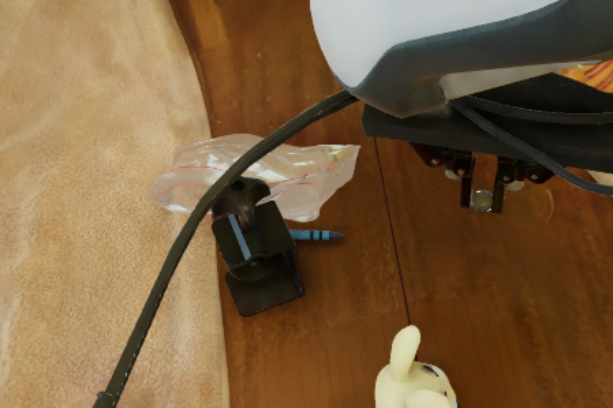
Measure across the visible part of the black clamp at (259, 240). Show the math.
Actual span ≈ 5.4 cm
Endpoints: (221, 255), (289, 229)
Apparent span = sqrt((289 - 221)^2 + (255 - 229)^2) = 73 px
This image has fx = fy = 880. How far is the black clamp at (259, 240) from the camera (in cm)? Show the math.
Depth = focal length * actual span / apparent span = 880 * 5.4 / 73 = 65.1 cm
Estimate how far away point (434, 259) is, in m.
0.69
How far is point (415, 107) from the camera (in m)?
0.38
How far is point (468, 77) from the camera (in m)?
0.37
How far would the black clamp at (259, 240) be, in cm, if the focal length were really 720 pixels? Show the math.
Depth = focal length * actual span / apparent span = 720 * 5.4 / 73 = 53.3 cm
